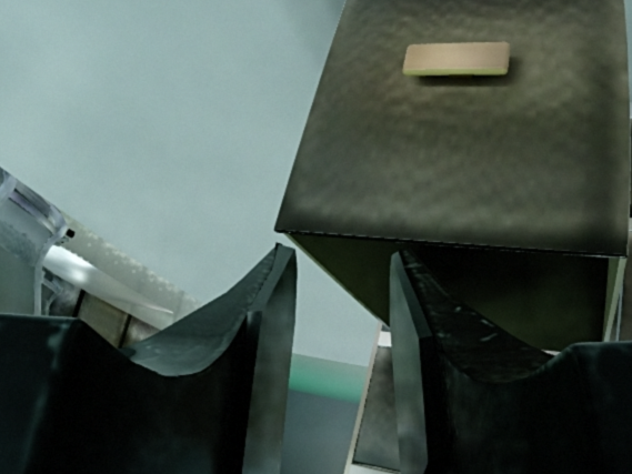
Question: So which is further, pixel column 220, row 103 or pixel column 551, row 88?
Answer: pixel column 220, row 103

Question: How far do you reckon pixel column 220, row 103 is from pixel column 551, row 88 (metres)? Just the number.
Answer: 0.275

Question: Compared to pixel column 455, row 386, how much farther from the lens is pixel column 410, row 160 (metres)? Just the number.
Answer: 0.108

Question: how far is it pixel column 324, row 139 to pixel column 410, row 160
I need it in metres. Just the number.
Answer: 0.033

Question: Are the camera and pixel column 324, row 139 separated by more than 0.1 m? Yes or no?
Answer: Yes.

